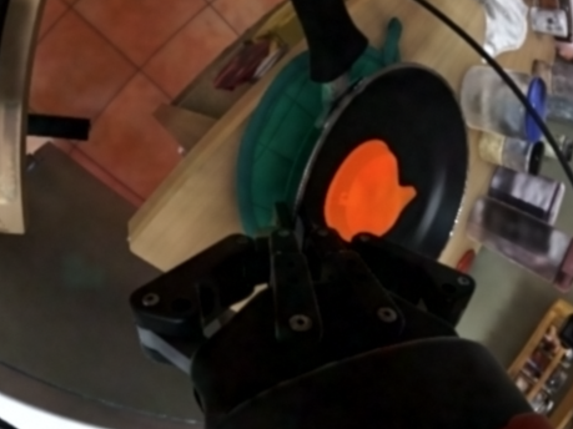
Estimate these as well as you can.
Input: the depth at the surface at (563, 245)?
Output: 0.281 m from the camera.
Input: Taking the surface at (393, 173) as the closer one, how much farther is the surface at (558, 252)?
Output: 0.068 m behind.
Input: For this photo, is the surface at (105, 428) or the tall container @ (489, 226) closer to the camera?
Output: Closer: the surface at (105, 428)
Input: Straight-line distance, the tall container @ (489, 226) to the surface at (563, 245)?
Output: My estimate is 0.126 m.
